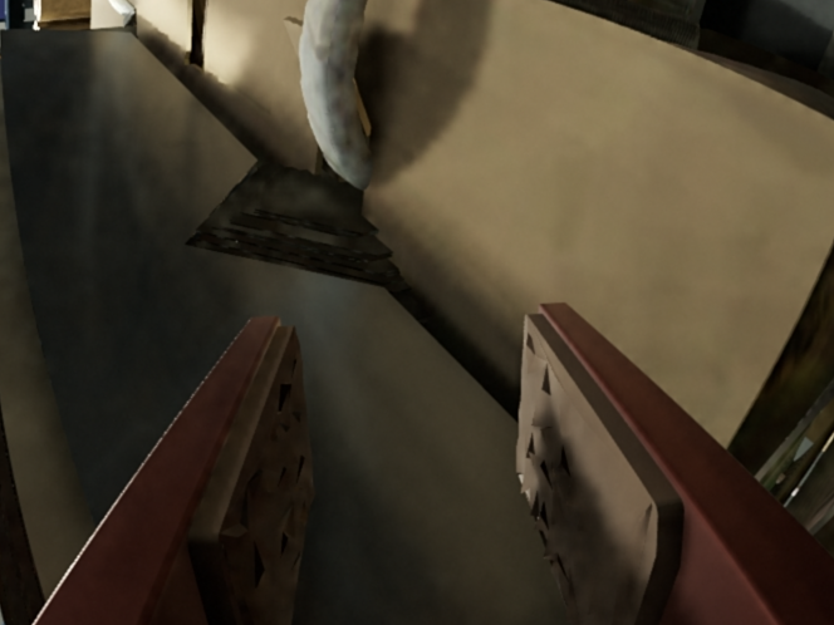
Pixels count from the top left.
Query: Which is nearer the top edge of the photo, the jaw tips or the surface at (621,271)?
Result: The surface at (621,271) is nearer the top of the photo than the jaw tips.
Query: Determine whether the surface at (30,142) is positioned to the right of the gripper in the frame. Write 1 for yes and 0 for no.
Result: 0
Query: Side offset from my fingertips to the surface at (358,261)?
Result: Roughly 9 mm to the left.
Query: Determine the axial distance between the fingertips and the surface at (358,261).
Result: Approximately 74 mm.
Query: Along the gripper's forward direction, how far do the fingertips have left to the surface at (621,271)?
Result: 23 mm or so.
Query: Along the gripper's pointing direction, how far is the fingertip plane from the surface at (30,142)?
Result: Estimated 122 mm.
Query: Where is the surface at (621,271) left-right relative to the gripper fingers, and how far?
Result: 35 mm to the right to line up with the surface at (621,271).
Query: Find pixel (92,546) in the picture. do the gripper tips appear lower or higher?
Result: In the picture, the gripper tips appear higher than pixel (92,546).
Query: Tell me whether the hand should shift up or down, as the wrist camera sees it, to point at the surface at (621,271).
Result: Move up in the image.
